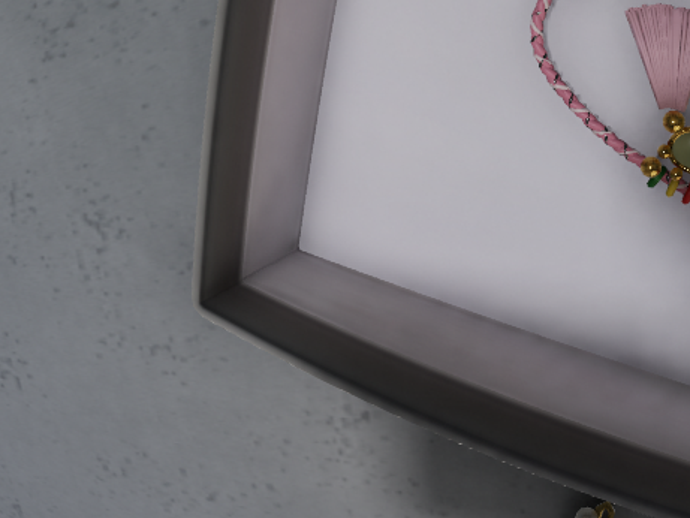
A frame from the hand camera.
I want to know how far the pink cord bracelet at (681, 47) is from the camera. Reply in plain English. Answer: From the look of it, the pink cord bracelet at (681, 47) is 12 cm from the camera.
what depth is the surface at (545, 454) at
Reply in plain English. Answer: From the lens, the surface at (545, 454) is about 13 cm away.
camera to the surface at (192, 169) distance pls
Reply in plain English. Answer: The surface at (192, 169) sits 20 cm from the camera.
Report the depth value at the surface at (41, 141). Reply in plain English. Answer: The surface at (41, 141) has a depth from the camera of 22 cm.
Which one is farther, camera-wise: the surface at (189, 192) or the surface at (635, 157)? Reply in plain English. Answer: Between the surface at (189, 192) and the surface at (635, 157), the greater distance from the camera belongs to the surface at (189, 192).
